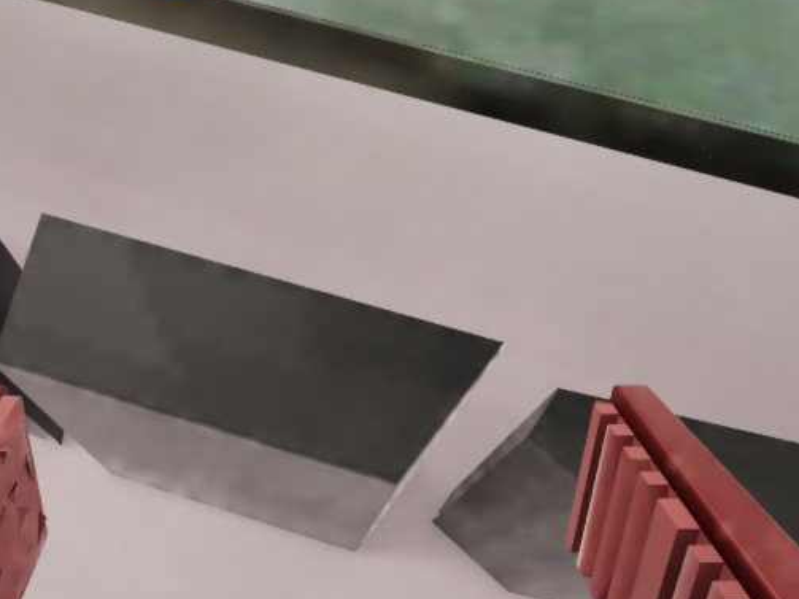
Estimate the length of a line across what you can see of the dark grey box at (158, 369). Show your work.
Physical size ≈ 33.5 cm
Opposite edges: (3, 325), (431, 448)
Size in pixels = √((431 - 3)² + (448 - 325)²) = 445 px
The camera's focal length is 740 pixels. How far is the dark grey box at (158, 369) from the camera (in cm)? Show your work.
Depth = focal length · physical size / size in pixels = 740 · 33.5 / 445 = 55.7 cm
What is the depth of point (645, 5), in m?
0.26
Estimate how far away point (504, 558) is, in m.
0.79
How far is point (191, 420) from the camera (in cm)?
54.1
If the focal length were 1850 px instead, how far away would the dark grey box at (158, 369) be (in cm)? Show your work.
Depth = focal length · physical size / size in pixels = 1850 · 33.5 / 445 = 139.3 cm
